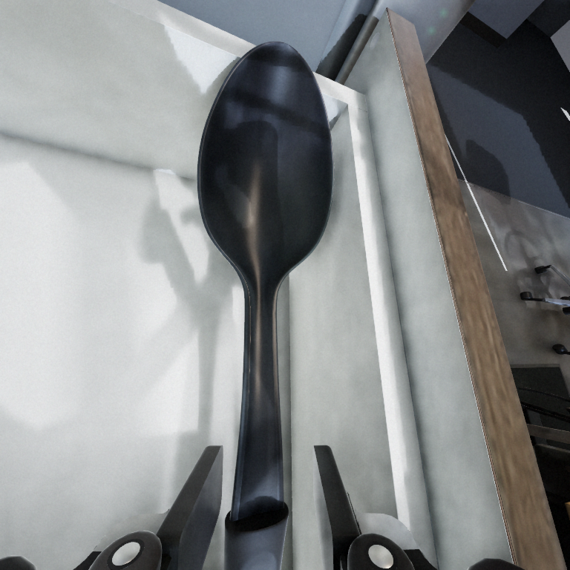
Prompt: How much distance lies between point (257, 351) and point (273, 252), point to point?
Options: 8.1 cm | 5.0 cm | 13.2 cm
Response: 5.0 cm

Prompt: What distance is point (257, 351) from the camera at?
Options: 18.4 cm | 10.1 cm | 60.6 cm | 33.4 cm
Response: 10.1 cm

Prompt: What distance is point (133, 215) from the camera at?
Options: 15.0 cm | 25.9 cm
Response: 15.0 cm

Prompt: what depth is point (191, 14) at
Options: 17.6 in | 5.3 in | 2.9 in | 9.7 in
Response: 5.3 in

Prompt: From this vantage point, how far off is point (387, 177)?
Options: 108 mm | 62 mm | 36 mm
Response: 108 mm

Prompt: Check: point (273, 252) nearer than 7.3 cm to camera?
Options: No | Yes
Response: No

